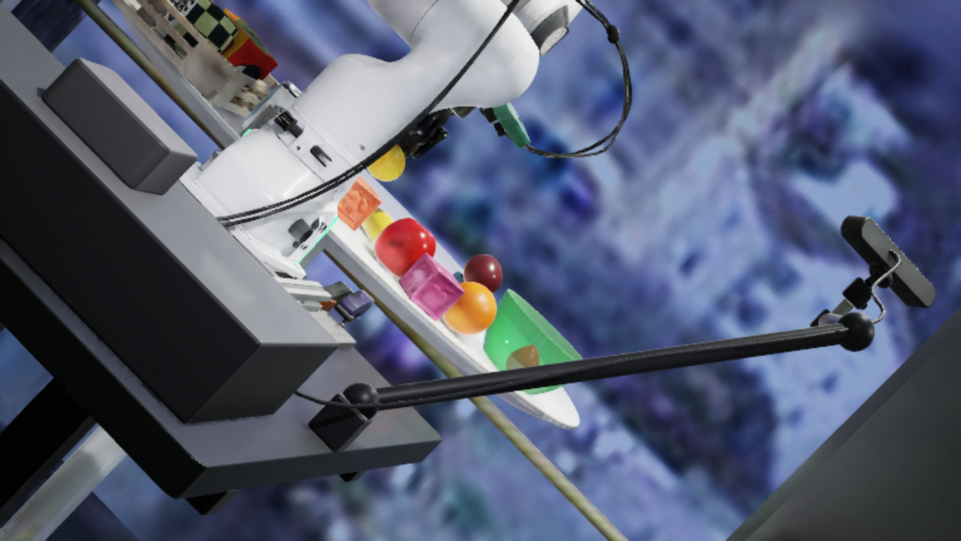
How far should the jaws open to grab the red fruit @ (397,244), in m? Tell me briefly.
The real-world width of the red fruit @ (397,244) is close to 0.07 meters.

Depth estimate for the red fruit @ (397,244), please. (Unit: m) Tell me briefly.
The red fruit @ (397,244) has a depth from the camera of 3.79 meters.

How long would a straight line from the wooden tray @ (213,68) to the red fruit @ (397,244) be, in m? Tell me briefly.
The distance of the wooden tray @ (213,68) from the red fruit @ (397,244) is about 0.32 meters.

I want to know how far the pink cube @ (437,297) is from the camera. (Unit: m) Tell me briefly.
From the lens, the pink cube @ (437,297) is about 3.77 meters away.

